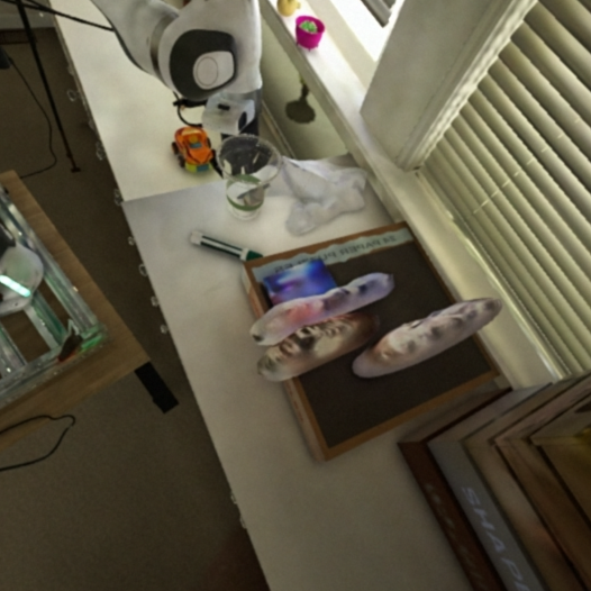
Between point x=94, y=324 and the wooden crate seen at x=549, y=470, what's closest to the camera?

The wooden crate seen at x=549, y=470.

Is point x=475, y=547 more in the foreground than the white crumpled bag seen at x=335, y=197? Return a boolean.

True

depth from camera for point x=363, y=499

Roughly 427 mm.

